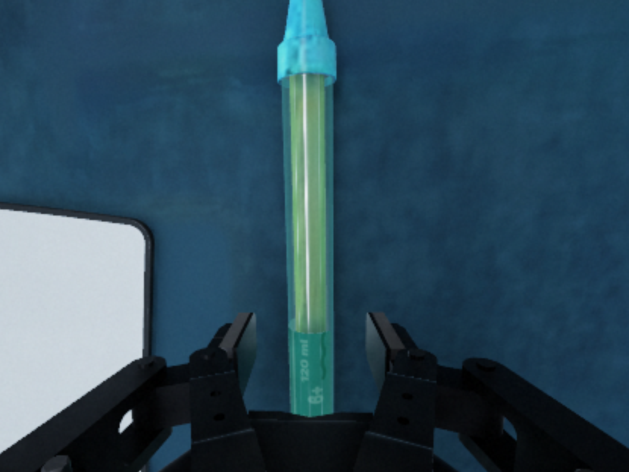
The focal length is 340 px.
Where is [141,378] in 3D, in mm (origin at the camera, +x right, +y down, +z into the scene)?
(-51, 42, 95)

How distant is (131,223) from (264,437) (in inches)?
6.51

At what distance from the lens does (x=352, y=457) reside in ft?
0.228

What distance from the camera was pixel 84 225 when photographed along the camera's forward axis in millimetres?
197

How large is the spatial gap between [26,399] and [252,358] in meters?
0.190

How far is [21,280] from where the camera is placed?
20.1 cm

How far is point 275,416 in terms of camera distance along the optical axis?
0.272 feet

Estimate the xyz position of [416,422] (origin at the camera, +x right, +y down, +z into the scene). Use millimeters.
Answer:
(21, 39, 72)

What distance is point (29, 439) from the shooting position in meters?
0.070

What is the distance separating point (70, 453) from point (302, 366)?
13.1 cm

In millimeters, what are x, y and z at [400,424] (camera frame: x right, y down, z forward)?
(17, 39, 71)

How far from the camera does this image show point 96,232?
0.197 metres

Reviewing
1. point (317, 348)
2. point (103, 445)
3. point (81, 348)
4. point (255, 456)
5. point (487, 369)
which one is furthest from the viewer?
point (81, 348)

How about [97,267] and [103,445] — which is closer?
[103,445]

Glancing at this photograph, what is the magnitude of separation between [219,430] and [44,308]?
204mm

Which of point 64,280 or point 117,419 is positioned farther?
point 64,280

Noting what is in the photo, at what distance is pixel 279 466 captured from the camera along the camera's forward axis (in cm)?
6.7

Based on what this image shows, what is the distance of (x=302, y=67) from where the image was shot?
0.538 ft

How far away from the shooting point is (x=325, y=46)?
0.166 m

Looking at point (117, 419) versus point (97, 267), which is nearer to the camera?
point (117, 419)

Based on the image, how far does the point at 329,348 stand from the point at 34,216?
192 millimetres

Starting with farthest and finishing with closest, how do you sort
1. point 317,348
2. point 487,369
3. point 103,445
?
point 317,348 → point 487,369 → point 103,445

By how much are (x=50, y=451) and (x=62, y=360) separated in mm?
183
